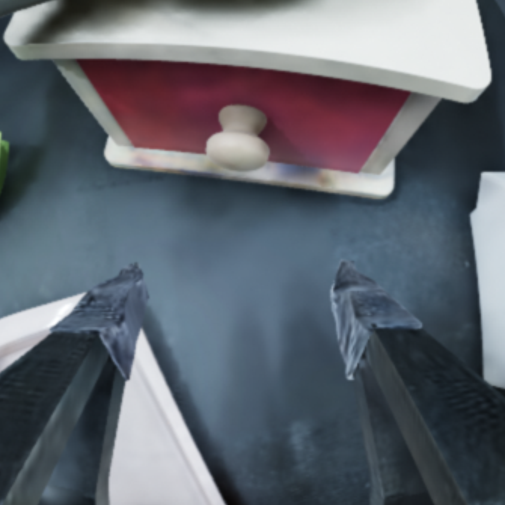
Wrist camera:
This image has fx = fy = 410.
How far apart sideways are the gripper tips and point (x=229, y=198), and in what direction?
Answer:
left by 0.2 inches
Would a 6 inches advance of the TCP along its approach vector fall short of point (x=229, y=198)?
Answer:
no
